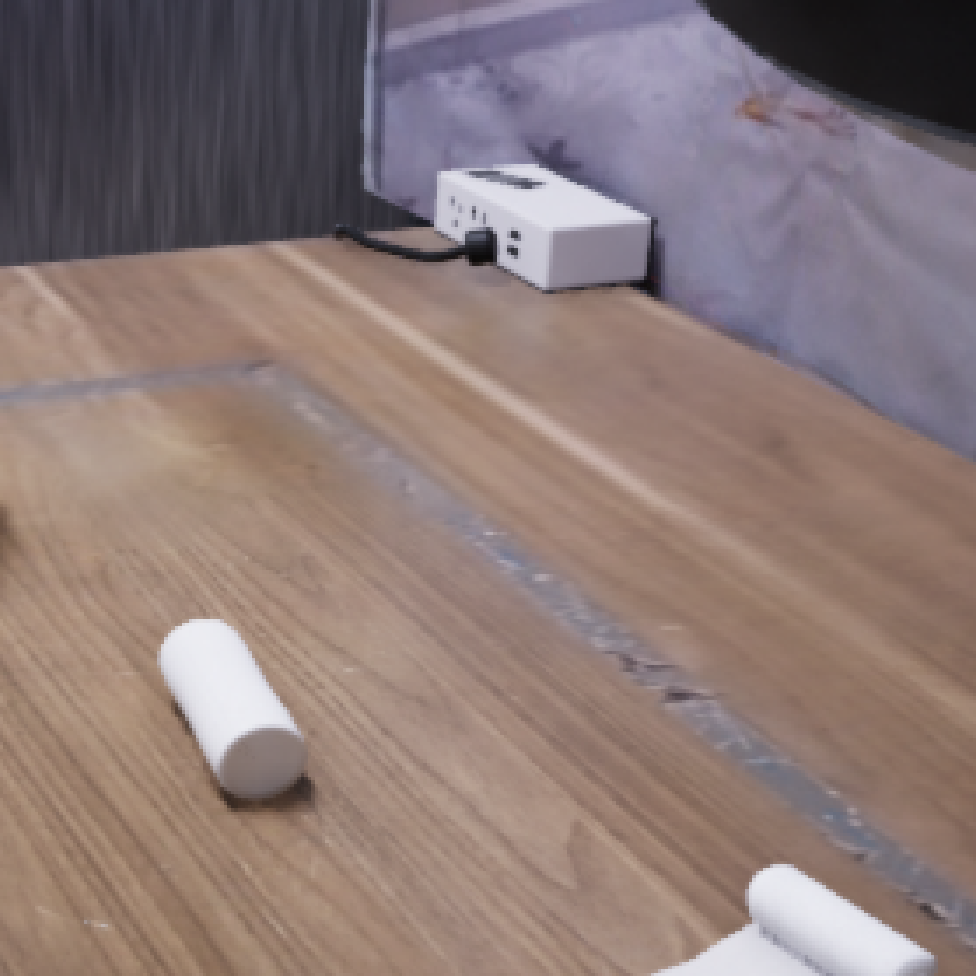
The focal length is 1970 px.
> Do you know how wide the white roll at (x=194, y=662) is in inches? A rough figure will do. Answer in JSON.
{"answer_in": 1}
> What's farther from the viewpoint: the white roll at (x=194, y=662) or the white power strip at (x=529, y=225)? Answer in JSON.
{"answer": "white power strip"}
